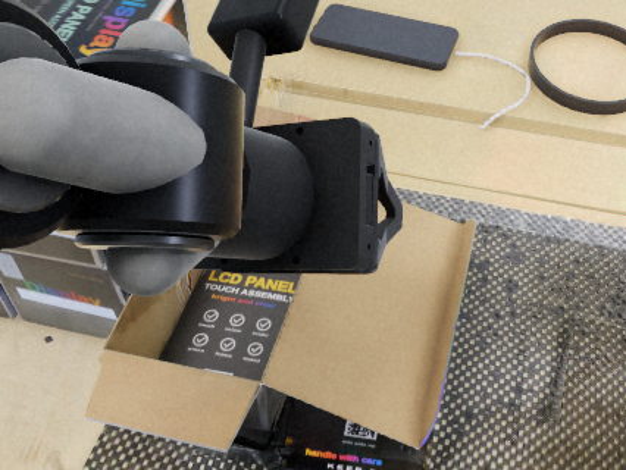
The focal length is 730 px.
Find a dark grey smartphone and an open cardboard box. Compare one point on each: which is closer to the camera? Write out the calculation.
Dark grey smartphone: pixel (390, 30), depth ≈ 81.9 cm
Open cardboard box: pixel (398, 337), depth ≈ 47.0 cm
Compare the depths: 47.0 < 81.9
Closer to the camera: open cardboard box
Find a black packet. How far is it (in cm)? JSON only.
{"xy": [285, 419], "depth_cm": 47.9}
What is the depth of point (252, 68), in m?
0.318
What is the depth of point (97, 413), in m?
0.384
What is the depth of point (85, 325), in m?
0.544
